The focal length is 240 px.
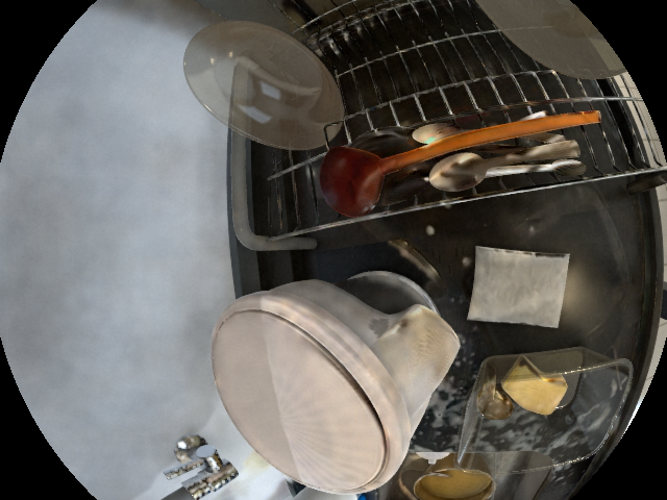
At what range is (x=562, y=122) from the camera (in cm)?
10.4

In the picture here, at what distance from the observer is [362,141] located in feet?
0.649

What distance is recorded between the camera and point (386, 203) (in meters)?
0.196

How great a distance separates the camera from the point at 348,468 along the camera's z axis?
0.338 ft

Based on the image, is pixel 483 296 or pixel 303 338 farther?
pixel 483 296

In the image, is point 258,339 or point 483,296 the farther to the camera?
point 483,296

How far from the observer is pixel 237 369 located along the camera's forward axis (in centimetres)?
14.7

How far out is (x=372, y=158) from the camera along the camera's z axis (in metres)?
0.188

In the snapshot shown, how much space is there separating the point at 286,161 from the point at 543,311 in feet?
1.334

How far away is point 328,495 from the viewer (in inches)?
5.85

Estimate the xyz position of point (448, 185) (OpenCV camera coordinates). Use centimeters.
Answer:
(9.2, -5.1, 16.9)

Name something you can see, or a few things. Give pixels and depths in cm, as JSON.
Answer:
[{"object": "orange handled red spoon", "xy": [356, 197], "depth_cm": 20.2}, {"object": "tap", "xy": [200, 483], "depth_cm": 14.3}, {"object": "metal dish rack", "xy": [242, 204], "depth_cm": 23.4}, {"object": "translucent plate", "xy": [243, 63], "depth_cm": 16.3}, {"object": "flat rectangular sponge", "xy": [502, 281], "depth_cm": 20.8}, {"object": "clear plastic tub", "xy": [529, 431], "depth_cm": 15.7}]

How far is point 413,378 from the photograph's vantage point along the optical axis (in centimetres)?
12.3

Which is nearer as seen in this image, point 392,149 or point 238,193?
point 392,149

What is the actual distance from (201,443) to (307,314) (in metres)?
0.315

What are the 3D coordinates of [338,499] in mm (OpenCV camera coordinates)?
(5, 254, 145)

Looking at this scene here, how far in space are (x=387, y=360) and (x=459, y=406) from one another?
9.22 inches

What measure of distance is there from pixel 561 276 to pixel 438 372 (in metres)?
0.185
